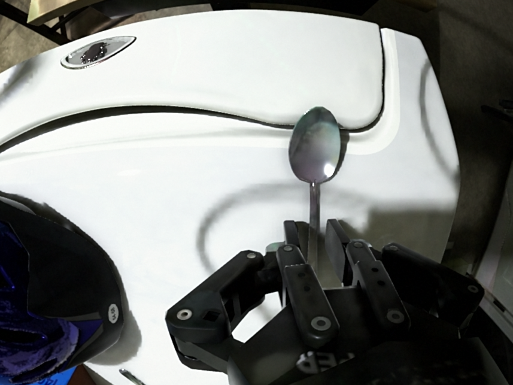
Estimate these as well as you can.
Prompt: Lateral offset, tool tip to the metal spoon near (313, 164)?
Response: Right: 0.3 centimeters.

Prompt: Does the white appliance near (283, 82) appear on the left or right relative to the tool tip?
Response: Left.

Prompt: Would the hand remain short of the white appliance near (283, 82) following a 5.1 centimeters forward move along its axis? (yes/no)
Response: No.

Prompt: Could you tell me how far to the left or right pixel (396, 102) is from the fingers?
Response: Right: 7.8 centimeters.

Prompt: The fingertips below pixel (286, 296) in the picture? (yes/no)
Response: No.

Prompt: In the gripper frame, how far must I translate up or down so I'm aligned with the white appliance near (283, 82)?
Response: Up: 10.4 centimeters.

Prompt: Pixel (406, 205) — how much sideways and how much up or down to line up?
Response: Right: 8.0 centimeters, up: 1.6 centimeters.

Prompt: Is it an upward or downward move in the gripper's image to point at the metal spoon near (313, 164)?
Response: Up.

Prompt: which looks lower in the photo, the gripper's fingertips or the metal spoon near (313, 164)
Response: The gripper's fingertips.

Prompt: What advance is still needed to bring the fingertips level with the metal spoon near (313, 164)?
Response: 1.4 centimeters.

